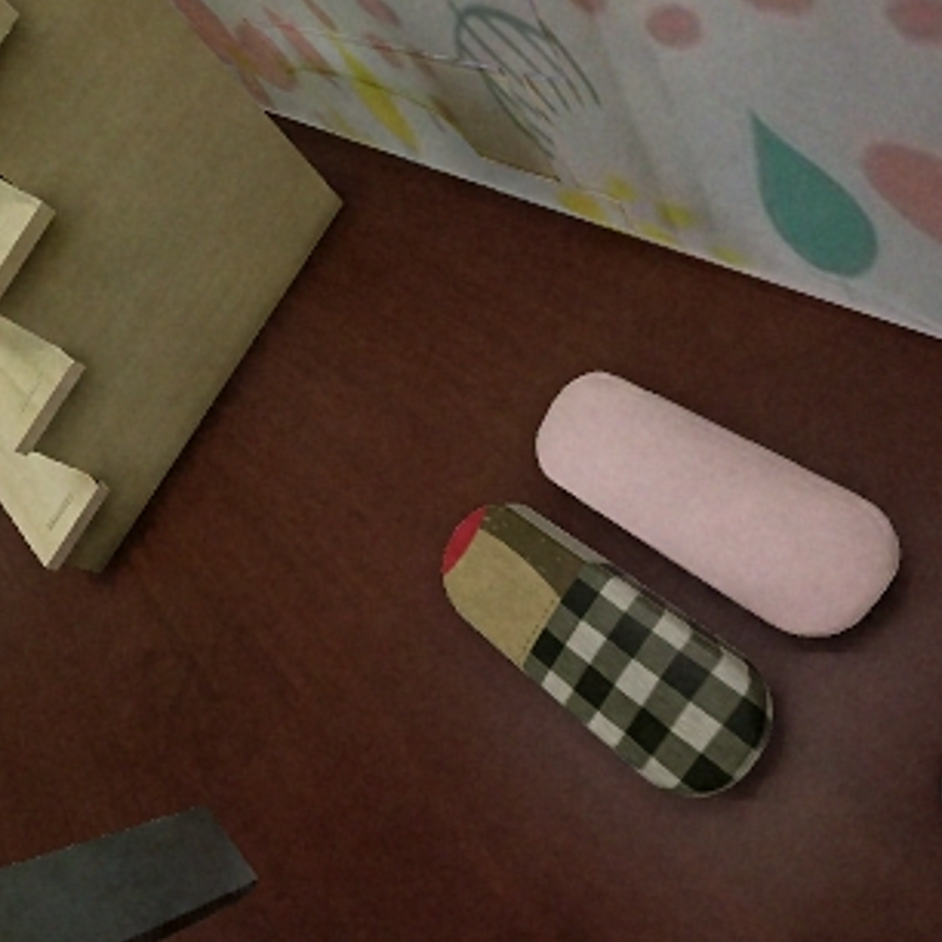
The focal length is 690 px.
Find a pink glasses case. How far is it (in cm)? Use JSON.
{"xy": [709, 503], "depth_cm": 27.7}
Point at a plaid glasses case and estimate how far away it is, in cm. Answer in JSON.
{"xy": [697, 724], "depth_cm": 25.5}
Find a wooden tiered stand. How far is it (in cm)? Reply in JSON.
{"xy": [100, 284], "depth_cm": 43.5}
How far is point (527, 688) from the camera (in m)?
0.329
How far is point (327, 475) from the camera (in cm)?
44.2
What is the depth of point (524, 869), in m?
0.303
